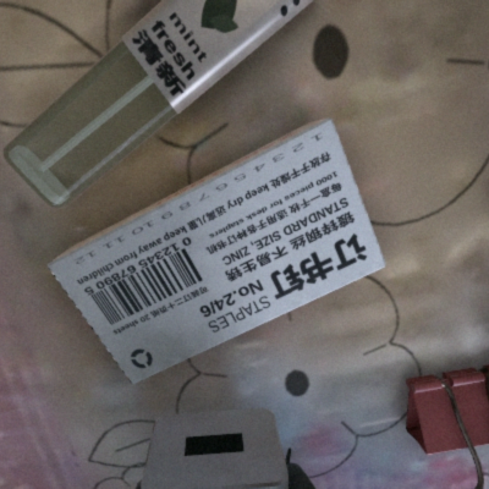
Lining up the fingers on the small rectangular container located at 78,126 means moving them 30mm left and 90mm up.
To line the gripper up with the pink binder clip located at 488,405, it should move 81mm right and 11mm up.
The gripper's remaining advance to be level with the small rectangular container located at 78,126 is 9mm.
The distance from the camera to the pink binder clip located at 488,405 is 97mm.
